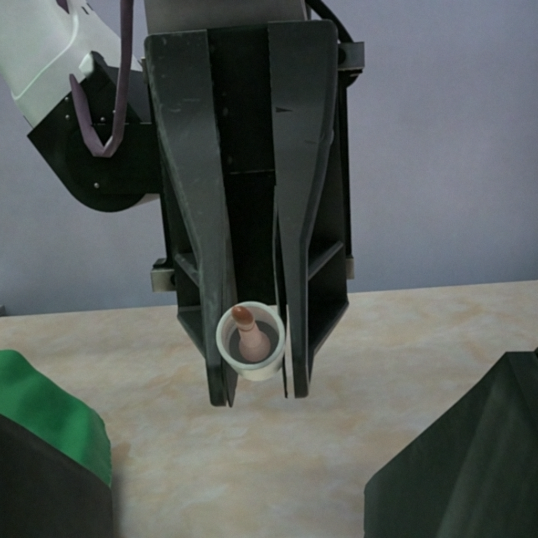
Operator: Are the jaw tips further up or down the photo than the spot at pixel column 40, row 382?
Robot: down
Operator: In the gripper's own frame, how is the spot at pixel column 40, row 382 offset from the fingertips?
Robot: 12.4 centimetres left, 8.0 centimetres down, 21.8 centimetres forward
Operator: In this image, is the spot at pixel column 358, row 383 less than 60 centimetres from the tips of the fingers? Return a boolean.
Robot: true
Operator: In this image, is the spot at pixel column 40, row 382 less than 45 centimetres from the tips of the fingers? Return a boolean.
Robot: true
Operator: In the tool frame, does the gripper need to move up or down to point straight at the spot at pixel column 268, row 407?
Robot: down
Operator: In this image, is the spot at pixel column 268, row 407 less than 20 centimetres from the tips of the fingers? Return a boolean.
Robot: false
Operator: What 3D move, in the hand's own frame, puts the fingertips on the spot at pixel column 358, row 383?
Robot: 7.4 centimetres right, 13.0 centimetres down, 32.7 centimetres forward
